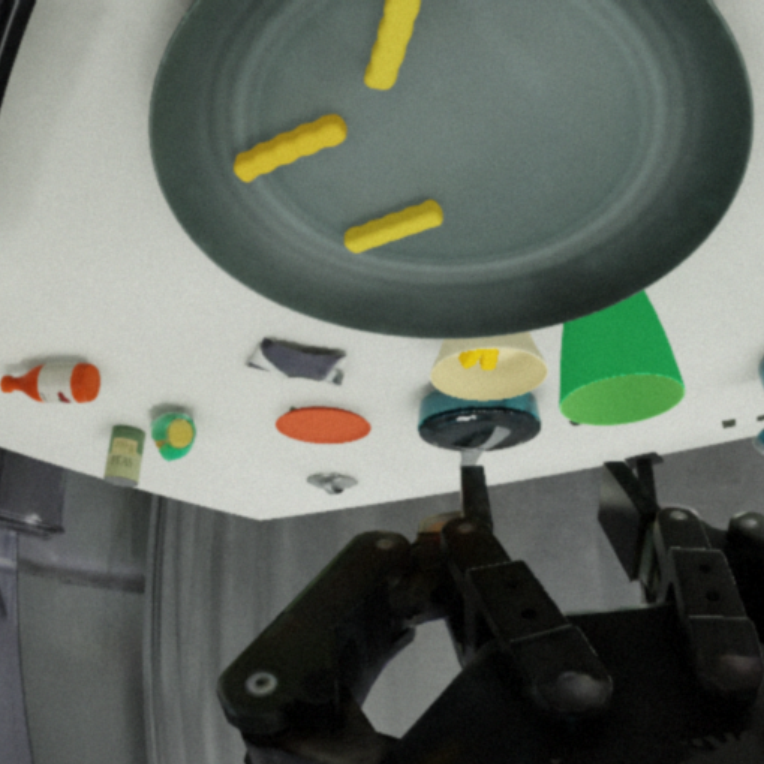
[INFO] the red ketchup bottle at [78, 390] distance from fingertips: 0.407 meters
[INFO] side offset from the fingertips to the dark crumpled rectangle at [322, 370]: 0.127 meters left
[INFO] end effector tip to the surface at [634, 252] distance: 0.166 meters
[INFO] hand lateral shift for the green cup at [628, 387]: 0.093 meters right
[INFO] fingertip aim correction toward the surface at [378, 204]: 0.063 meters left; 0.097 meters up
[INFO] the frying pan at [463, 432] sideways distance from gripper: 0.012 meters left
